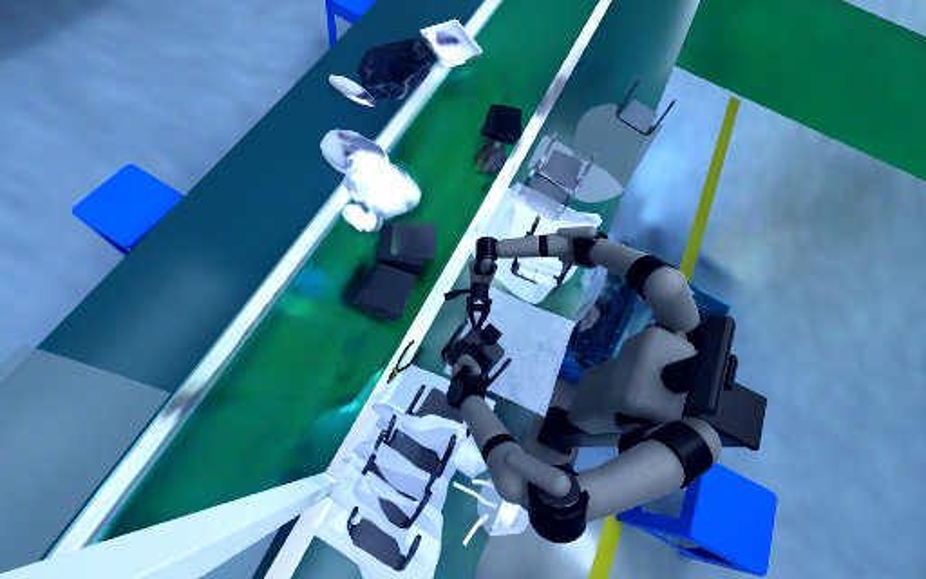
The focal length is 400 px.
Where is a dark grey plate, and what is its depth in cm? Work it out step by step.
Pixel: (387, 294)
Edge pixels: (382, 309), (396, 268)
Size in pixels = √((396 − 382)² + (309 − 268)²) = 43 px
Actual size ≈ 14.2 cm
Depth = focal length × actual size ÷ size in pixels = 400 × 14.2 ÷ 43 = 132.1 cm
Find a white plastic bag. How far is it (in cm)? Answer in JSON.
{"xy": [378, 185], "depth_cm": 134.9}
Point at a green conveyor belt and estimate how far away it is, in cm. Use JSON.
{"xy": [228, 435], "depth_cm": 107.7}
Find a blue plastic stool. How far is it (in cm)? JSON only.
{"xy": [738, 536], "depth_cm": 139.1}
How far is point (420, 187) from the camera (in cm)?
144.7
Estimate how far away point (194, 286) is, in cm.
120.2
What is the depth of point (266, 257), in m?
1.26
